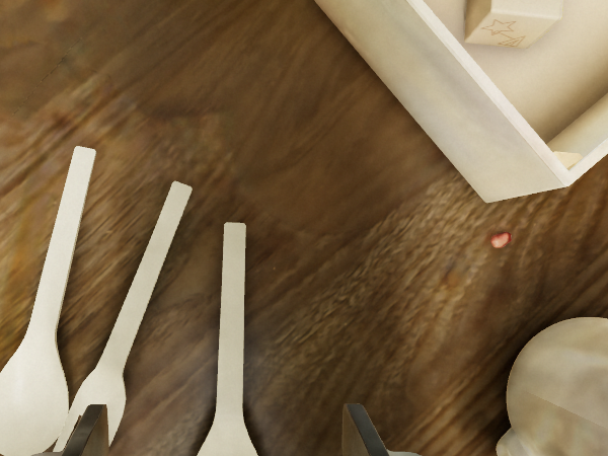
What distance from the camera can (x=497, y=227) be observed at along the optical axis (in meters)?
0.270

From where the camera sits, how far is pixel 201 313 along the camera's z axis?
0.810ft

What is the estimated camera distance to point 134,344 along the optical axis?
9.51 inches

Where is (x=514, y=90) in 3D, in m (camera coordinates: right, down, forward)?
(0.099, -0.066, 0.269)

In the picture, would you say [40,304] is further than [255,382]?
No

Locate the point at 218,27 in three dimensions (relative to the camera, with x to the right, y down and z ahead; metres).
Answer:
(-0.043, -0.099, 0.256)

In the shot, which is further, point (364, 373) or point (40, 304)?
point (364, 373)

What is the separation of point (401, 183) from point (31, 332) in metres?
0.189

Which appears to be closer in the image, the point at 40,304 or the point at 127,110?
the point at 40,304

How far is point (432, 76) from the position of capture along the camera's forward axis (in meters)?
0.227

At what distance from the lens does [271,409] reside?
0.819 ft

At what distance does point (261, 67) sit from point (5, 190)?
13.9cm

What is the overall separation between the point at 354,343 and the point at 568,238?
0.116 m

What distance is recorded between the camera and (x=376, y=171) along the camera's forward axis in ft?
0.863

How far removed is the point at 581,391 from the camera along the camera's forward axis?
0.212 meters

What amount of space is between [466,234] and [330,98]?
0.094 meters

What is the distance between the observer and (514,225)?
0.272 metres
